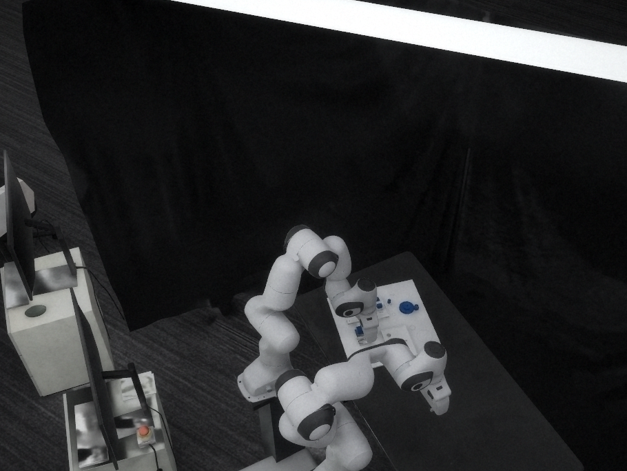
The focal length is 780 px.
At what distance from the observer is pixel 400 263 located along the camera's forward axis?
136.16 inches

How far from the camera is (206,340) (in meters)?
4.111

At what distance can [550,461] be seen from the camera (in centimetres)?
280.8

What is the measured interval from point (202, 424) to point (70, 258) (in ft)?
3.292

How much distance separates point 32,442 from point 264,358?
151.7 cm

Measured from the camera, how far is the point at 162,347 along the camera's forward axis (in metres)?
4.087

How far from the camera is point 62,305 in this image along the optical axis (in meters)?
3.589

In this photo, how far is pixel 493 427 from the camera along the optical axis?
2904 mm

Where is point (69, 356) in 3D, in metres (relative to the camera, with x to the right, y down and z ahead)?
(-1.156, 0.576, 3.739)

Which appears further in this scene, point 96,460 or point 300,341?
point 300,341

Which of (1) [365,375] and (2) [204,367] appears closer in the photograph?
(1) [365,375]

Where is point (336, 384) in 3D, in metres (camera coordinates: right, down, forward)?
(0.065, 0.419, 2.202)

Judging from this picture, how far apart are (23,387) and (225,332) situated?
1.036m

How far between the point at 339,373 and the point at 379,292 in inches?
45.35

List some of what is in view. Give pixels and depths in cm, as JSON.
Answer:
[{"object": "stop button box", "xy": [148, 436], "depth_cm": 310.5}]

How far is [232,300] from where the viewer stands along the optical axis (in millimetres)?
4288

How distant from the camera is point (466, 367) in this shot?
3.084 m
